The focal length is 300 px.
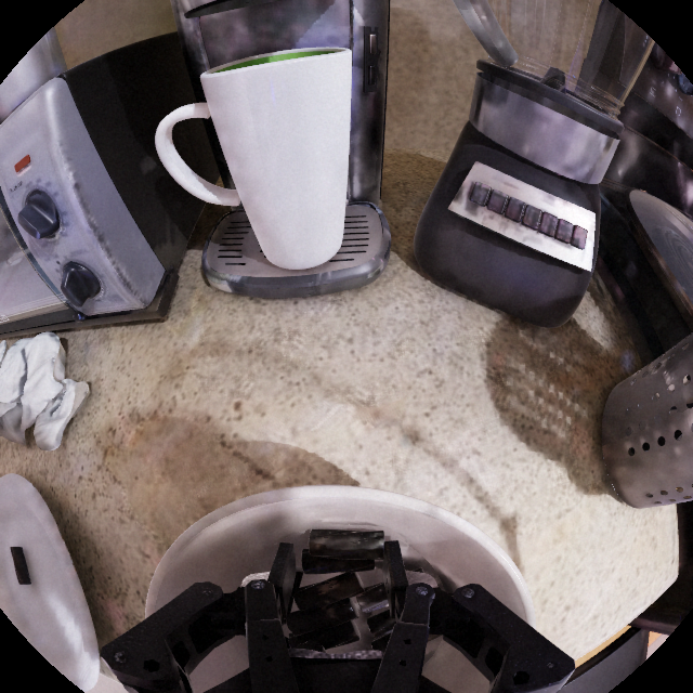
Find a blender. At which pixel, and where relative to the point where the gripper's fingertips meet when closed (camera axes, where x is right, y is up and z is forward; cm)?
[501,201], offset (10.6, 20.5, 3.4)

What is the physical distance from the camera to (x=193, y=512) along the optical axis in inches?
6.15

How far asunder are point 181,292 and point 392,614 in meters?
0.28

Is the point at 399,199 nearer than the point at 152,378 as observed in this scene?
No

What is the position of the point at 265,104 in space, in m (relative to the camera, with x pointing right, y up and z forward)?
(-0.037, 0.111, 0.102)

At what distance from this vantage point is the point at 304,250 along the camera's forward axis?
19.8cm

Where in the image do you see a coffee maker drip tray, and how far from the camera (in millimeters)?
(249, 256), 230 millimeters

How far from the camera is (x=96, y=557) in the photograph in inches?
5.12

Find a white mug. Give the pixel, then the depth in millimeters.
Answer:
(259, 102), 100 millimeters

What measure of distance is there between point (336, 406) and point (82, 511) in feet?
0.75

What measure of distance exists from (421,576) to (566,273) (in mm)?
209

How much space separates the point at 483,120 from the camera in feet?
0.55

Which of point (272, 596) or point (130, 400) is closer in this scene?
point (272, 596)

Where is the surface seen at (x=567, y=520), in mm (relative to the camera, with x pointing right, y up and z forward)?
(155, -121, 143)

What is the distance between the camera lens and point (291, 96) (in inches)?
3.98

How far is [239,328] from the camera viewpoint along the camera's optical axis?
220 mm

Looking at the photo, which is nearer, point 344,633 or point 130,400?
point 344,633

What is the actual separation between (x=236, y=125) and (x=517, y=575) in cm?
22.9

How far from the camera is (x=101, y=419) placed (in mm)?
184

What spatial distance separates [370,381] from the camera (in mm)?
198
